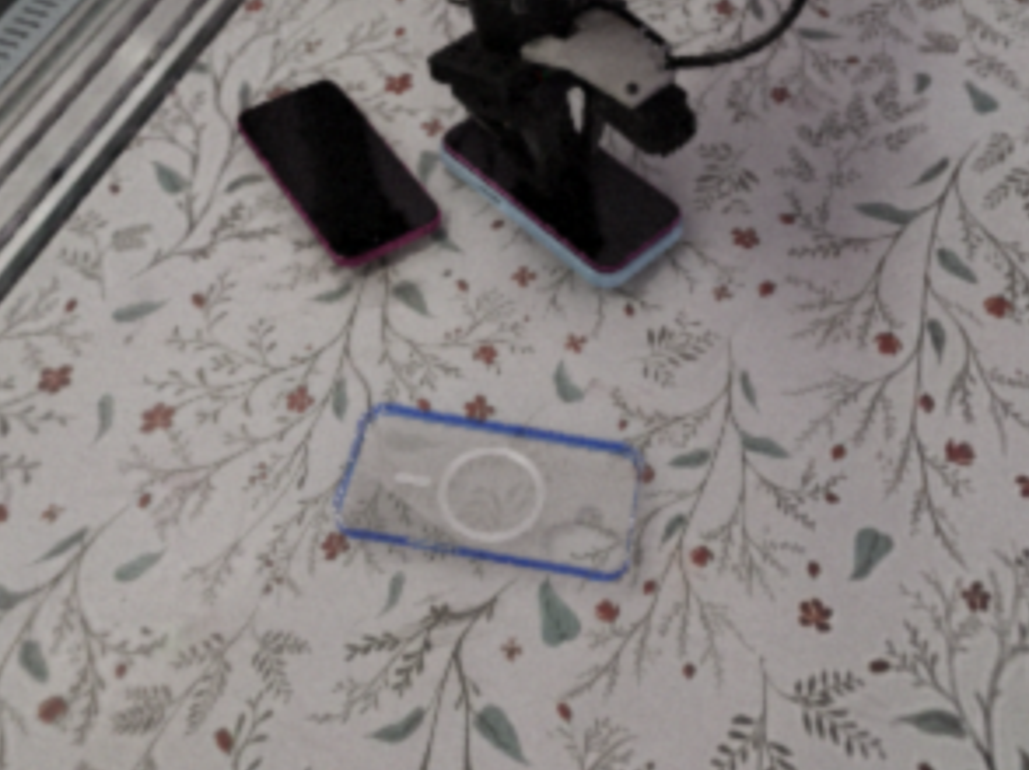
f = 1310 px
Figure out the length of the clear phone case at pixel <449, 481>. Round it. 0.15 m
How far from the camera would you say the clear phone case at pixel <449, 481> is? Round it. 0.67 m
